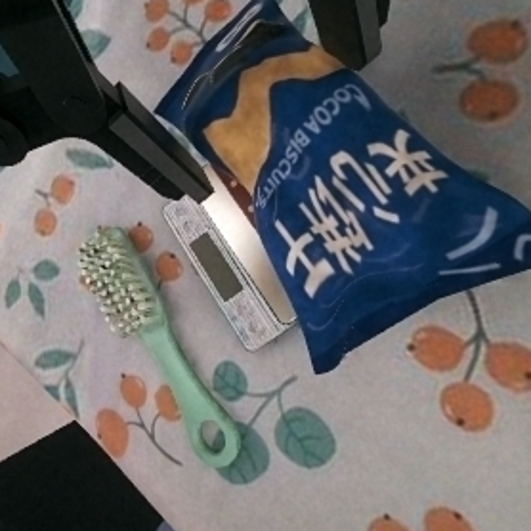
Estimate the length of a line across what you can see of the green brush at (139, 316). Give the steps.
Real size ≈ 15.5 cm
Edge pixels: (93, 236), (224, 465)
Size in the image = √((224 − 93)² + (465 − 236)²) = 264 px
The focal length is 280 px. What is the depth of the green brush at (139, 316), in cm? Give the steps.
Distance from the camera = focal length × real size ÷ size in the image = 280 × 15.5 ÷ 264 = 16.4 cm
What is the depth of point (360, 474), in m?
0.144
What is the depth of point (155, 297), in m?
0.180
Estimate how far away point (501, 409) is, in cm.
13.0
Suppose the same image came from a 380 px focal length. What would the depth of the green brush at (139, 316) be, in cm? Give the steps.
Distance from the camera = focal length × real size ÷ size in the image = 380 × 15.5 ÷ 264 = 22.3 cm
